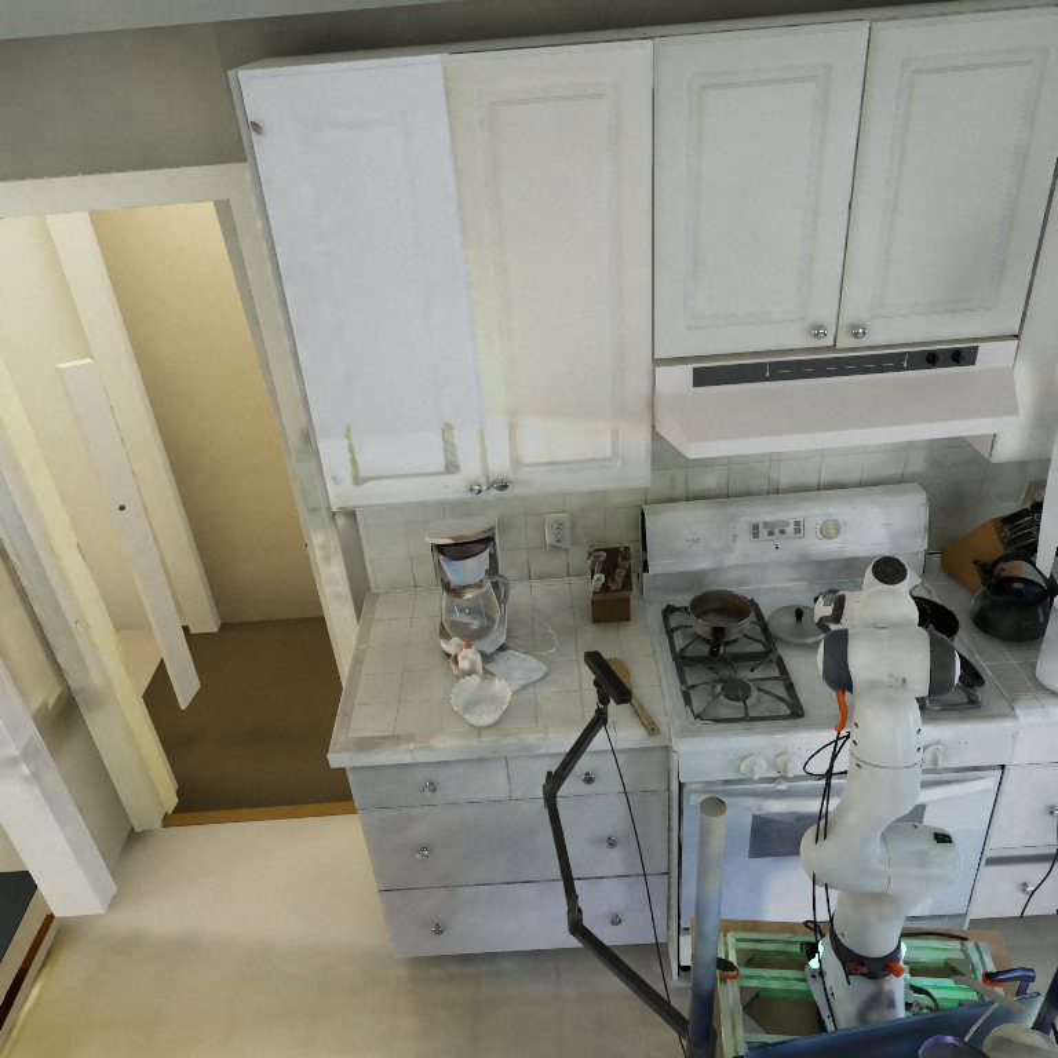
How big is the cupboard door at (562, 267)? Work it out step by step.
Physical size ≈ 89.6 cm
Endpoints: (546, 46), (579, 491)
Size in the image = sqrt((579 - 546)^2 + (491 - 46)^2) = 446 px
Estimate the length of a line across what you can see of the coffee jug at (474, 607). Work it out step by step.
Physical size ≈ 14.1 cm
Endpoints: (442, 607), (498, 607)
Size in the image = 498 - 442 = 56 px
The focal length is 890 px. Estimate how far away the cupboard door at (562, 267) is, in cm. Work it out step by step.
Distance = focal length * physical size / size in the image = 890 * 89.6 / 446 = 178.8 cm
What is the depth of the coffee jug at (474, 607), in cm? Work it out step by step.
Distance = focal length * physical size / size in the image = 890 * 14.1 / 56 = 224.1 cm
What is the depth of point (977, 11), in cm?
156.0
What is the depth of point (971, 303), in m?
1.82
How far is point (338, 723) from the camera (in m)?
2.10
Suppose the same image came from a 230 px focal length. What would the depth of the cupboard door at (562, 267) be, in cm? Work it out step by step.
Distance = focal length * physical size / size in the image = 230 * 89.6 / 446 = 46.2 cm
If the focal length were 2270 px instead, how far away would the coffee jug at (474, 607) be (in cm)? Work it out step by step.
Distance = focal length * physical size / size in the image = 2270 * 14.1 / 56 = 571.6 cm
